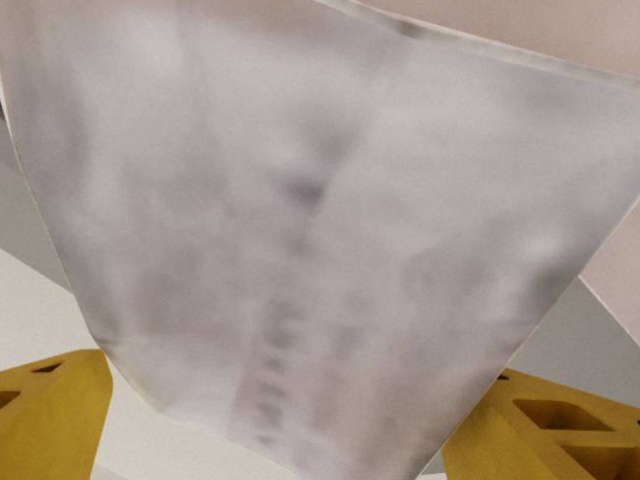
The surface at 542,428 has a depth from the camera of 7.5 cm.
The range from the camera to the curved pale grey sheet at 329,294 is 6.3 cm.
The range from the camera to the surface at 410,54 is 4.7 cm.
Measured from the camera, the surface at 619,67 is 11.8 cm away.
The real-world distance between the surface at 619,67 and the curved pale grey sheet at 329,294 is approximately 10.9 cm.
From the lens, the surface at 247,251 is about 6.1 cm away.
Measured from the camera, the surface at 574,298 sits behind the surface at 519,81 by 110.7 cm.
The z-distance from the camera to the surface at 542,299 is 5.9 cm.
